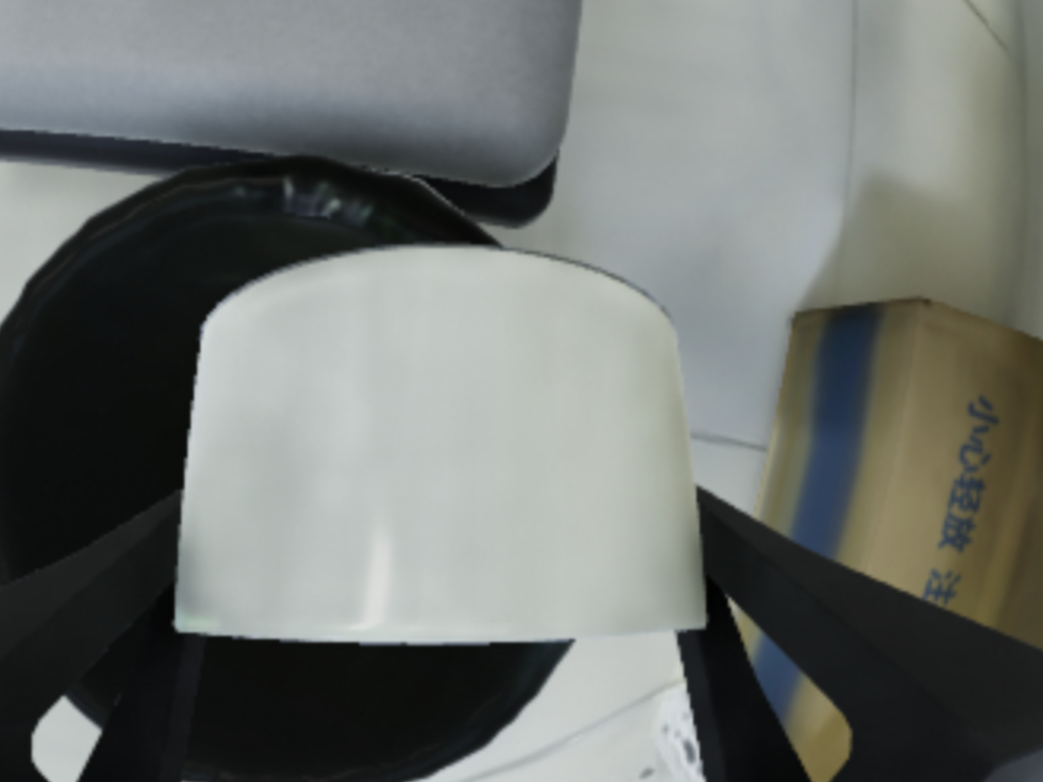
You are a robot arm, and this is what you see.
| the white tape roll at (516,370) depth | 7.8 centimetres |
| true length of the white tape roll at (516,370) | 6.6 centimetres |
